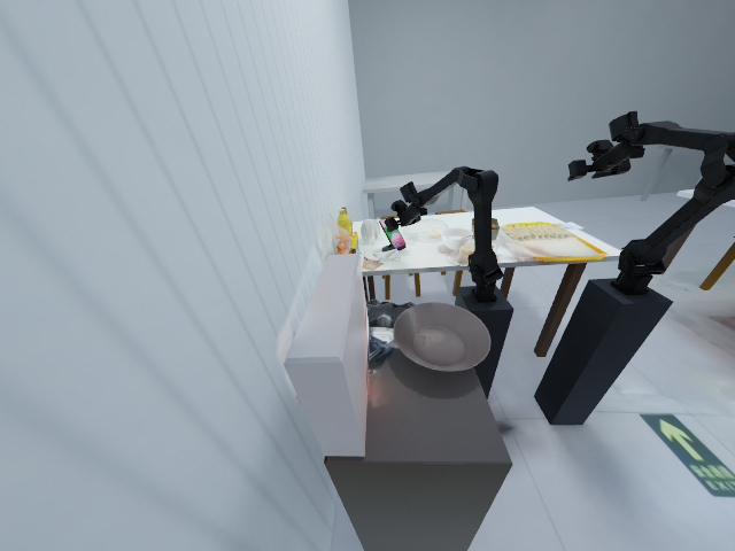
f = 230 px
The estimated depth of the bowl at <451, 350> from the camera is 61.1cm.
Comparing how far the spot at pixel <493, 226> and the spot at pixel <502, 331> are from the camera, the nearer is the spot at pixel <502, 331>.
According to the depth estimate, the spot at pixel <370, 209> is 269.6cm from the camera.
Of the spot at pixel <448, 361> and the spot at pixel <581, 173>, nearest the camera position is the spot at pixel <448, 361>.
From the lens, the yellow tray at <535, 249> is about 104.2cm away.
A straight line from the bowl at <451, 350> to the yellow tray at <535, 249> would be 75.2cm long.
